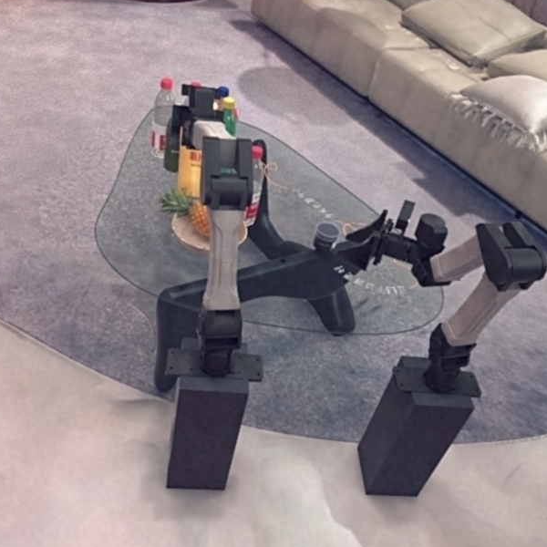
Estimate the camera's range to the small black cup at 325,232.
1.61 m
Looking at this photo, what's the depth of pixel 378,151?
2.98 m
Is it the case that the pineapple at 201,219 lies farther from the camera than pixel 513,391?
Nope
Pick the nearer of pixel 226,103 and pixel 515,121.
Pixel 226,103
